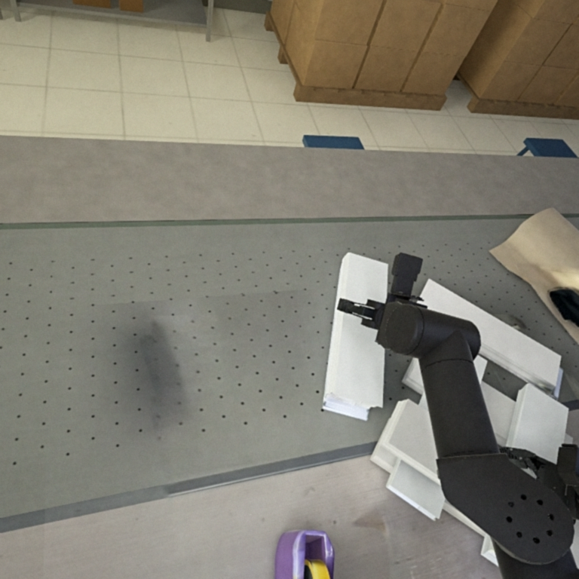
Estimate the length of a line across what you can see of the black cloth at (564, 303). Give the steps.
Real size ≈ 9.0 cm
Edge pixels: (564, 288), (564, 319)
Size in the image = 319 - 288 = 31 px
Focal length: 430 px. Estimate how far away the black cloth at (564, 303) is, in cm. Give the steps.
Depth = focal length · real size / size in the image = 430 · 9.0 / 31 = 124.8 cm
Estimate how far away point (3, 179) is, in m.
1.04
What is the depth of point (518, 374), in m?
1.07
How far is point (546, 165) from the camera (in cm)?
168.6
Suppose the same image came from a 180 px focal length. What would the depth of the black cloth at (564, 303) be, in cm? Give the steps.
Depth = focal length · real size / size in the image = 180 · 9.0 / 31 = 52.3 cm
